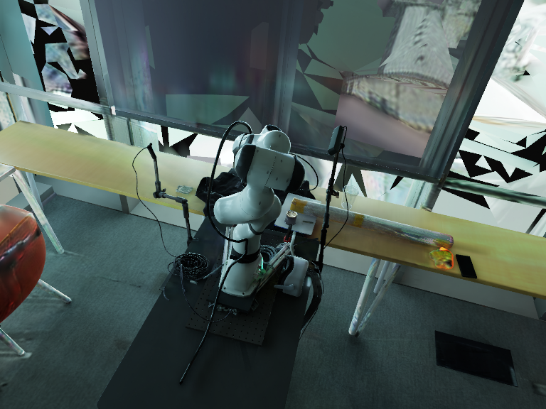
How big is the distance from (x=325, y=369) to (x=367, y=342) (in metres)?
0.332

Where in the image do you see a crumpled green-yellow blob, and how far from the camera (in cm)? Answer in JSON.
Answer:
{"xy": [446, 256], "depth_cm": 197.2}

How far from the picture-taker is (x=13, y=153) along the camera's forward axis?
239.5 centimetres

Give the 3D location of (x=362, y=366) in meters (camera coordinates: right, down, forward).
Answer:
(0.508, 0.924, 2.260)

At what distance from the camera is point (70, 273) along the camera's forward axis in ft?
8.533

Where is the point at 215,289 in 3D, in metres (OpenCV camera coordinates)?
(-0.232, 0.345, 1.612)

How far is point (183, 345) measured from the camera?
147.5 cm

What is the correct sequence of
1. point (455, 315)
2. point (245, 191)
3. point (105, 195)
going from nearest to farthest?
1. point (245, 191)
2. point (455, 315)
3. point (105, 195)

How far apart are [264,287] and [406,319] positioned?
127.5 cm

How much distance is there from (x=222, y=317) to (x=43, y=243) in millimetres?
1230

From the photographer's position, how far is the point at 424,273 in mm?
2844

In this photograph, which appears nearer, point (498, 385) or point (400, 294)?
point (498, 385)

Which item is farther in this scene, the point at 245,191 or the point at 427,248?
the point at 427,248

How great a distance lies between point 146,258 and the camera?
9.021 feet

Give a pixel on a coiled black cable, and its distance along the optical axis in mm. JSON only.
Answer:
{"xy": [204, 273], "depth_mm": 1728}

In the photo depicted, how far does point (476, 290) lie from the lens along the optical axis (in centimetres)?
276.0

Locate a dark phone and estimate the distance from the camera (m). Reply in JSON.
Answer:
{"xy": [463, 266], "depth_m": 1.953}

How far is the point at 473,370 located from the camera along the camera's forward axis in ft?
7.535

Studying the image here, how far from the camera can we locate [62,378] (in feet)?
6.779

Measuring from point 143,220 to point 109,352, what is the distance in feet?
3.615

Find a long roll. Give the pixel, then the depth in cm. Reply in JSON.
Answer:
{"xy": [358, 219], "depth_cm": 207.4}

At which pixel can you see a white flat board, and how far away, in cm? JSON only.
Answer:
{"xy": [300, 228], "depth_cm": 205.2}
